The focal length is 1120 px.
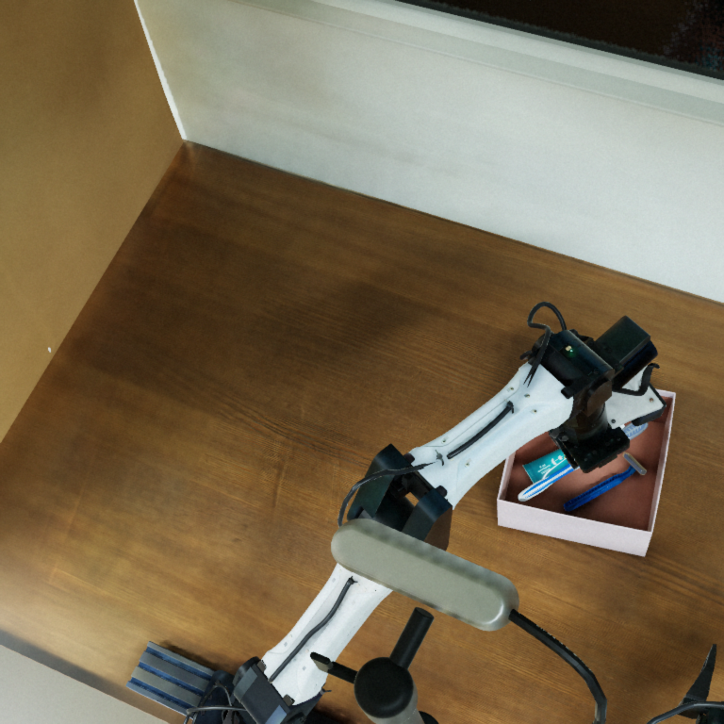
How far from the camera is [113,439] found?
1.585 meters

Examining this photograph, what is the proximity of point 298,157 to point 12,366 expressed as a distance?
0.528 metres

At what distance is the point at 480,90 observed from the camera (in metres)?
1.397

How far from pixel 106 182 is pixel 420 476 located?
2.593 ft

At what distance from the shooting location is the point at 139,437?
158.1cm

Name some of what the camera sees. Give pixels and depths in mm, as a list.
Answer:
- blue razor (581, 500): 1446 mm
- black cable (524, 621): 492 mm

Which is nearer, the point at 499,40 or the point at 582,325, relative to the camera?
the point at 499,40

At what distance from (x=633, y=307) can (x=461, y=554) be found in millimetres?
434

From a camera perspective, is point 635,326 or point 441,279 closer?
point 635,326

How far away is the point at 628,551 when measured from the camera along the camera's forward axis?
1.411 m

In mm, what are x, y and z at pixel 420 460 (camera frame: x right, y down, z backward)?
(58, 97, -1102)

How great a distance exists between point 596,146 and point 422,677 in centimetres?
69.1

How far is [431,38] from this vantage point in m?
1.381

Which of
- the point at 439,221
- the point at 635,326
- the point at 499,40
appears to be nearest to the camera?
the point at 635,326

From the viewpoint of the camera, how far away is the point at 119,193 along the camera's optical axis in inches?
66.32

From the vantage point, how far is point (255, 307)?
1.658 metres

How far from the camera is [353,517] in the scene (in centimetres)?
115.2

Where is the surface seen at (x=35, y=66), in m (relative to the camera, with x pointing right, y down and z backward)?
(-0.405, -0.366, -1.389)
